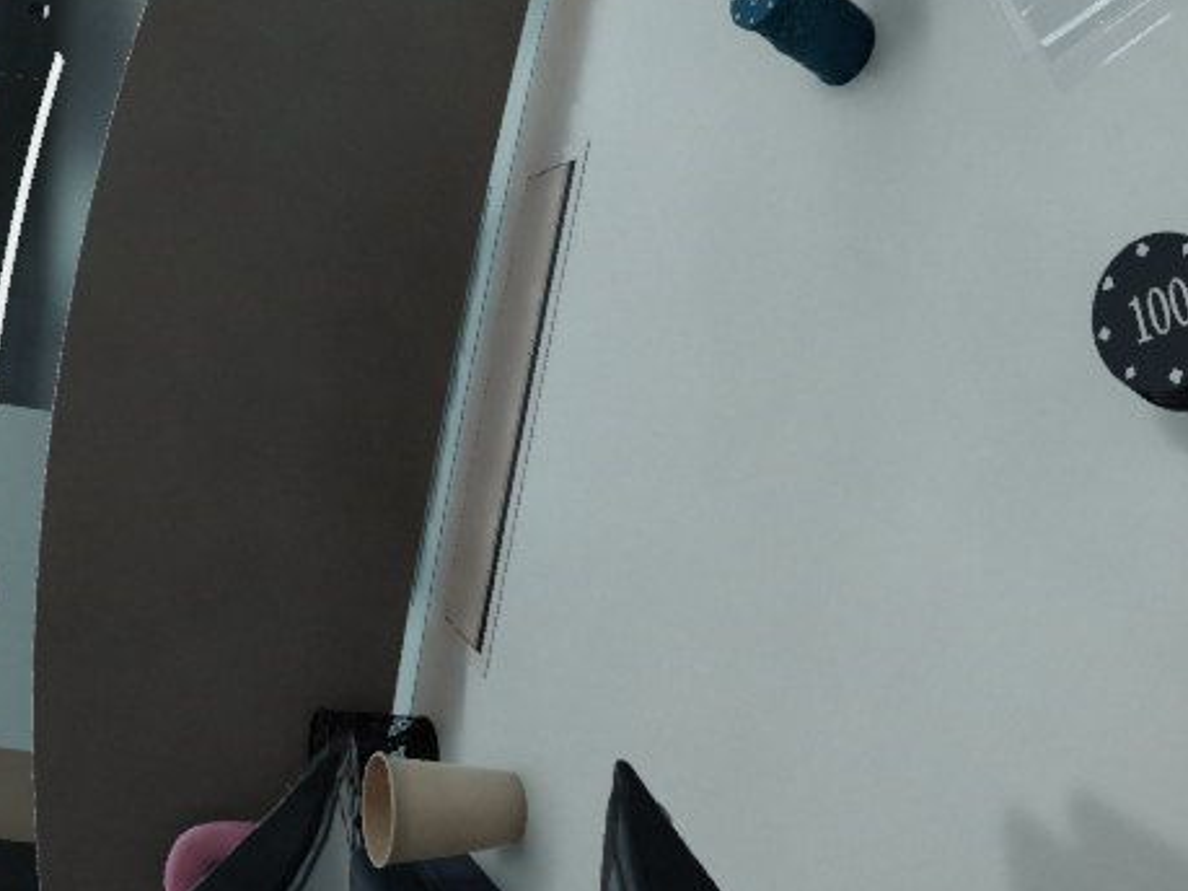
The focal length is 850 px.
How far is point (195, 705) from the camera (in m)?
0.655
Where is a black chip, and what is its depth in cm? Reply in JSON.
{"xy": [1166, 332], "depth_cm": 15.4}
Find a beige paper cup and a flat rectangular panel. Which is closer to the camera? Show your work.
Beige paper cup: pixel (433, 806), depth: about 48.2 cm
Flat rectangular panel: pixel (467, 584), depth: about 66.2 cm
Depths: 48.2 < 66.2
Closer to the camera: beige paper cup
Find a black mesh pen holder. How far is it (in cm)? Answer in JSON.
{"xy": [428, 749], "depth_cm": 66.8}
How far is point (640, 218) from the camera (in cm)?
49.4
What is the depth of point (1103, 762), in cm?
19.7
